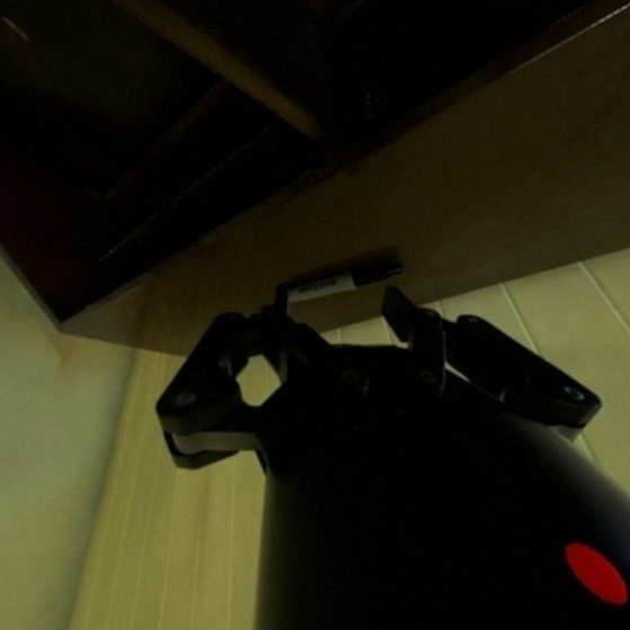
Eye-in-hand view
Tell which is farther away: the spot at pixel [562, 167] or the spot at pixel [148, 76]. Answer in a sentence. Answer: As for the spot at pixel [562, 167] and the spot at pixel [148, 76], the farther away is the spot at pixel [148, 76].
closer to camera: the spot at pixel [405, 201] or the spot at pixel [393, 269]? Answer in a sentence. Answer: Out of the spot at pixel [405, 201] and the spot at pixel [393, 269], closest to the camera is the spot at pixel [405, 201].
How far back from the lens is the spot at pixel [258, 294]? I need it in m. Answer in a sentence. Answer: The depth of the spot at pixel [258, 294] is 0.287 meters.
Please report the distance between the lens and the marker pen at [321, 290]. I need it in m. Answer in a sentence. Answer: In camera coordinates, the marker pen at [321, 290] has a depth of 0.263 meters.
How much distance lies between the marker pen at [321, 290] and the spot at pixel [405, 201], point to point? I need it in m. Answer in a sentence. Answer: Taking depth into account, the marker pen at [321, 290] and the spot at pixel [405, 201] are 0.117 meters apart.
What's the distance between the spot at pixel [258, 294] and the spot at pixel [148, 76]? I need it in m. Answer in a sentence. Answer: Measured point to point, the spot at pixel [258, 294] and the spot at pixel [148, 76] are 0.302 meters apart.
